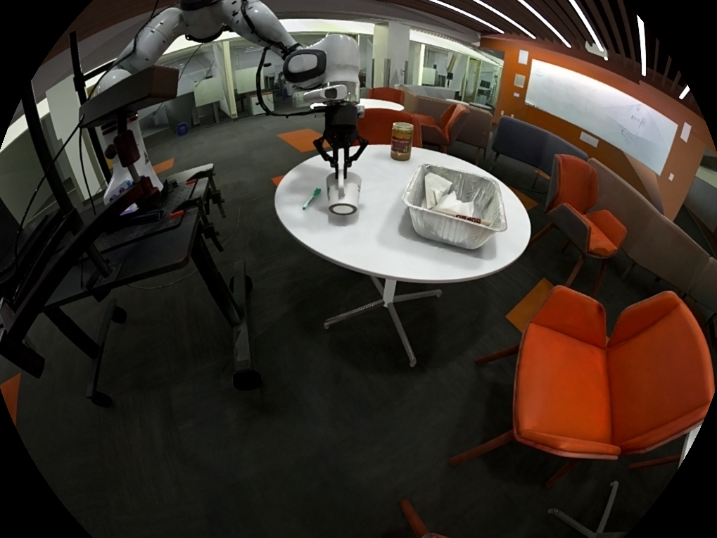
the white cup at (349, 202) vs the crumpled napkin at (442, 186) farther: The crumpled napkin.
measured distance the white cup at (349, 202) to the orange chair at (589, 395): 1.000m.
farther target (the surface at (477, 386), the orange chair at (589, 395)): The surface at (477, 386).
